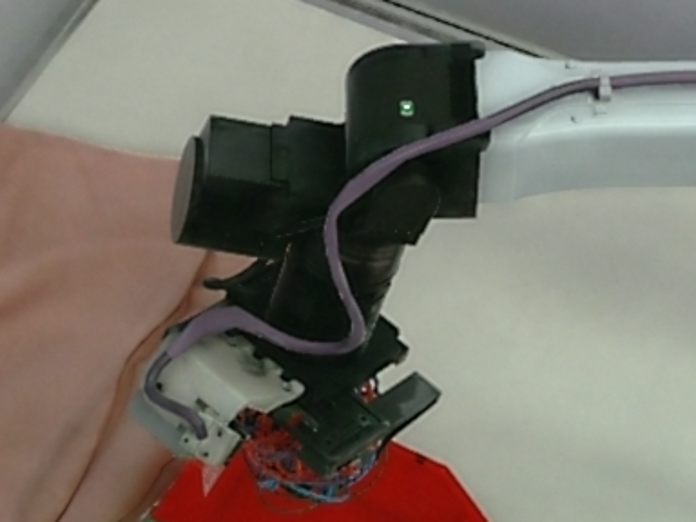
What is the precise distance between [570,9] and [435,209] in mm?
664

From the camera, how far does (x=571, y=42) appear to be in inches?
64.05

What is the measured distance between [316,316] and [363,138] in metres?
0.128

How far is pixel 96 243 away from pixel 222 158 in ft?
1.467

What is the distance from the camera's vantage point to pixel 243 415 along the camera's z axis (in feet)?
3.811

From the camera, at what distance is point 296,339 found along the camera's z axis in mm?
1061

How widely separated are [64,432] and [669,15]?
57.1 cm

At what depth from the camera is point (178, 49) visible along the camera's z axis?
5.117 ft

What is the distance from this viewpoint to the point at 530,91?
3.198 ft

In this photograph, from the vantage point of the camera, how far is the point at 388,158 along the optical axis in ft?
3.085

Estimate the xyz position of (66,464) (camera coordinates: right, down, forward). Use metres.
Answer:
(-0.182, 0.131, 1.323)

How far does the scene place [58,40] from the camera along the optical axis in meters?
1.577

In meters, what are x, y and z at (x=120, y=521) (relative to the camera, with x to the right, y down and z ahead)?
(-0.142, 0.162, 1.280)

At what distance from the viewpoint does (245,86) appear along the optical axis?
1541mm

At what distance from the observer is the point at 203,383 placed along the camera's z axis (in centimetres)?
103.5

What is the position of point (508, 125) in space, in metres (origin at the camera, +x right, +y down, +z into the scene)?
(0.076, -0.064, 0.962)

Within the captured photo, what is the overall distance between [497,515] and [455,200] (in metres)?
0.399

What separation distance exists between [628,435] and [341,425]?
0.353m
